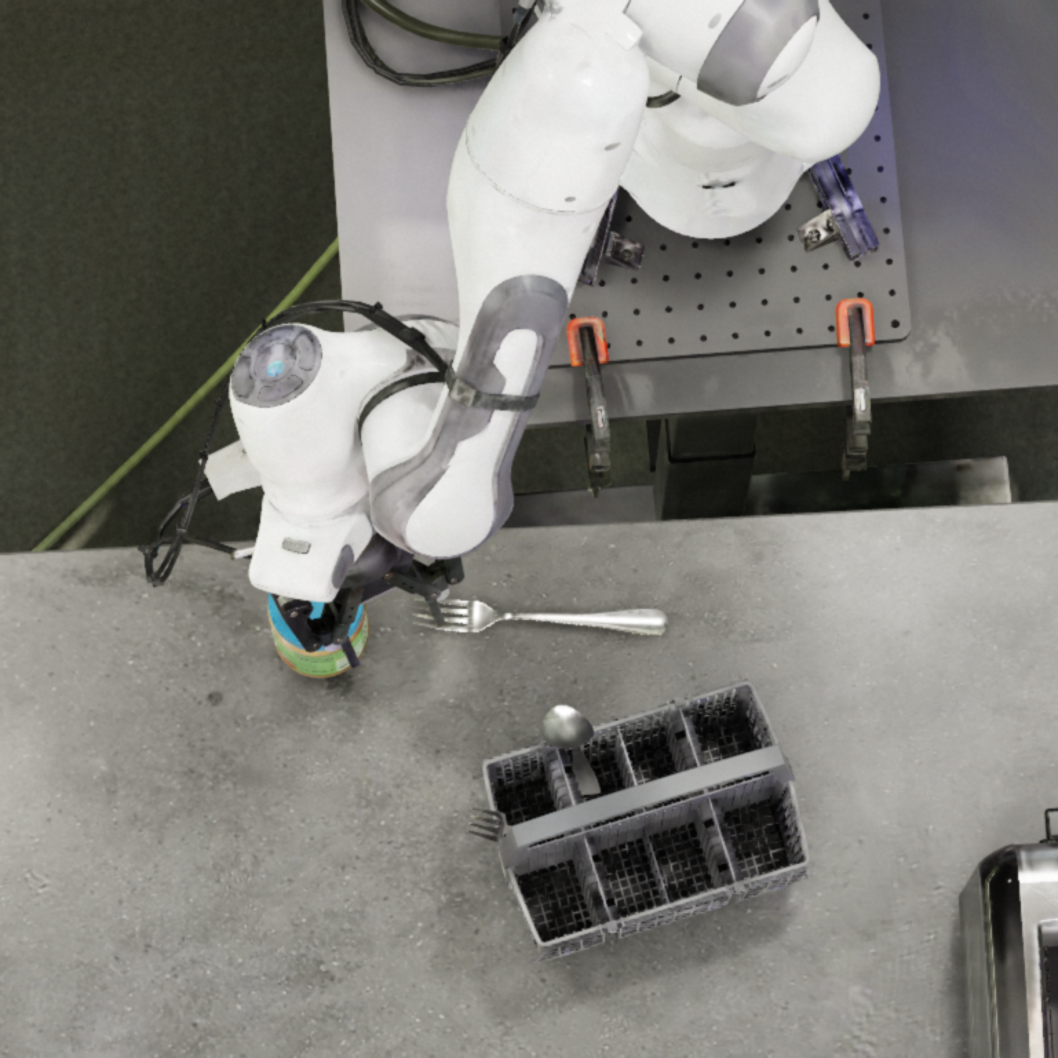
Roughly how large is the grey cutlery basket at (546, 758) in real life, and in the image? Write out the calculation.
Real size: about 23.0 cm
Edge pixels: (501, 864), (793, 772)
Size in the image = sqrt((793 - 501)^2 + (864 - 772)^2) = 306 px
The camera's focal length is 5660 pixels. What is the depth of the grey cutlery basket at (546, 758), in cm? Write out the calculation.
Depth = focal length * real size / size in the image = 5660 * 23.0 / 306 = 425.4 cm
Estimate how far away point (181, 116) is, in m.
5.50
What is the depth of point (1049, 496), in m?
5.45
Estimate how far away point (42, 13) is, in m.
5.52
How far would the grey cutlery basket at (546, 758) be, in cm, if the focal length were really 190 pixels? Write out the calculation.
Depth = focal length * real size / size in the image = 190 * 23.0 / 306 = 14.3 cm
